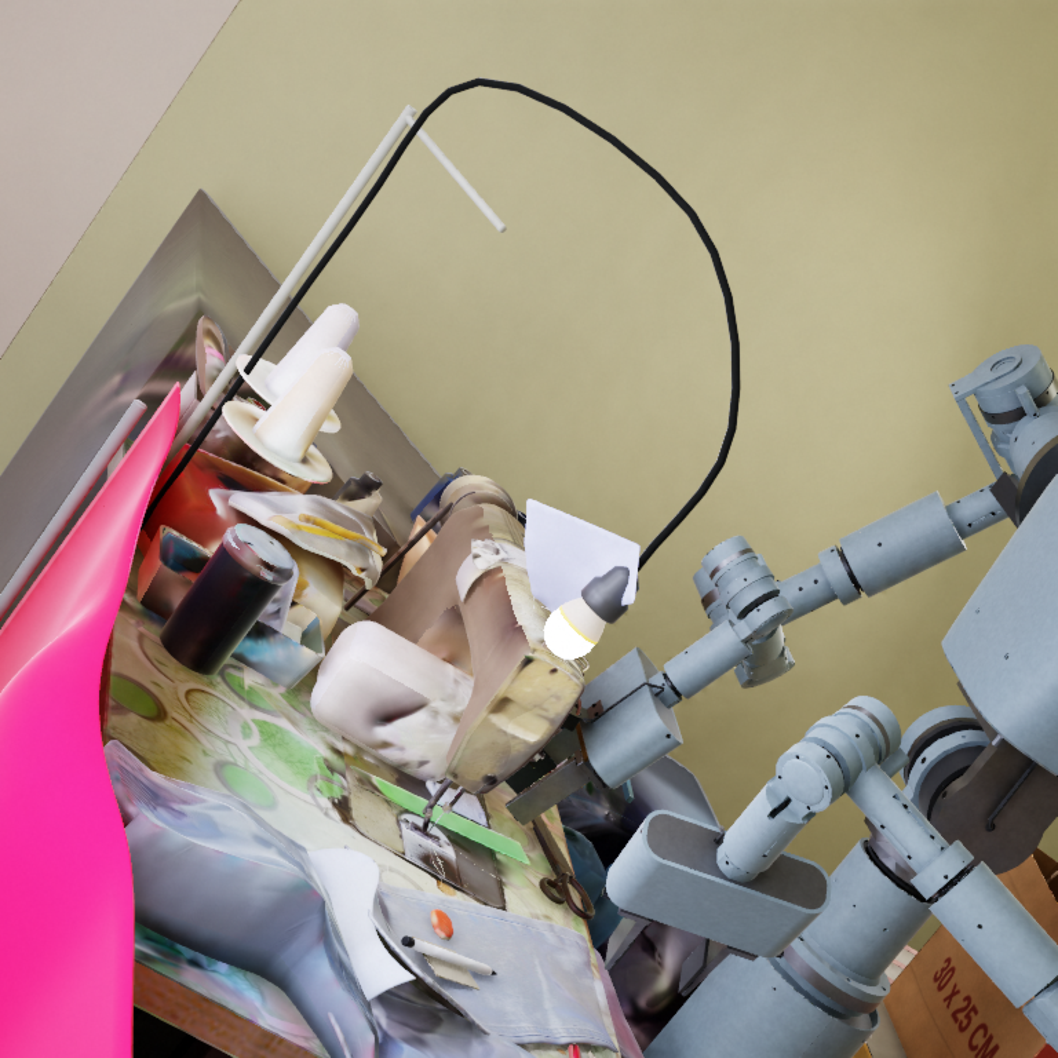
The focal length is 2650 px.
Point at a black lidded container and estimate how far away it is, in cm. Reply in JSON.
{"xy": [256, 543], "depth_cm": 252.7}
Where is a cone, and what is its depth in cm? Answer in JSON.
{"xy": [280, 434], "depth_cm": 253.3}
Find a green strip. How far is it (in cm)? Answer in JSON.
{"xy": [469, 827], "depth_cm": 263.9}
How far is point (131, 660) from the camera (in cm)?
247.7
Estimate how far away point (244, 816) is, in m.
2.202
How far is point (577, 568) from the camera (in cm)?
241.4
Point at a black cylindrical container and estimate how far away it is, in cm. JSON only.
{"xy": [222, 601], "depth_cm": 251.6}
